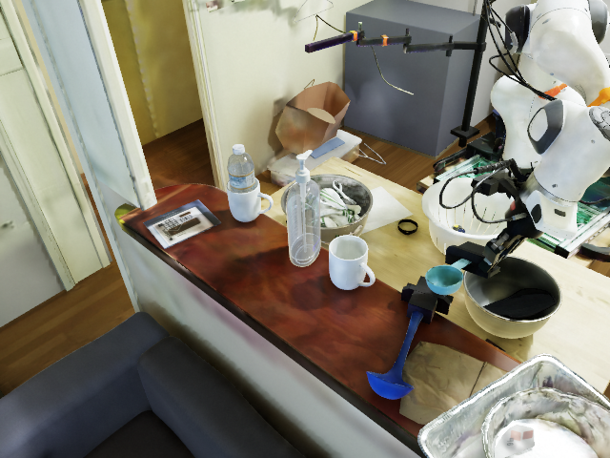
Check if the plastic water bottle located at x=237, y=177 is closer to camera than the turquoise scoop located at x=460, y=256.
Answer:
nope
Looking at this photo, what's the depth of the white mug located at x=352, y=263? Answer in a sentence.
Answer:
Its depth is about 104.8 centimetres.
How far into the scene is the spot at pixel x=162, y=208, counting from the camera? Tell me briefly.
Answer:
Estimated at 137.1 centimetres.
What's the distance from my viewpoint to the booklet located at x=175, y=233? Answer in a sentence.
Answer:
It's 128.2 centimetres away.
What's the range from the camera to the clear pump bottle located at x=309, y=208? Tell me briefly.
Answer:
Looks like 107.4 centimetres.
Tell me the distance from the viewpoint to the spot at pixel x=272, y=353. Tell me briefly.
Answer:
123.9 centimetres from the camera.
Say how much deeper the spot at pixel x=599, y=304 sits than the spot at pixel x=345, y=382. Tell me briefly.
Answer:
Something like 32.9 centimetres.
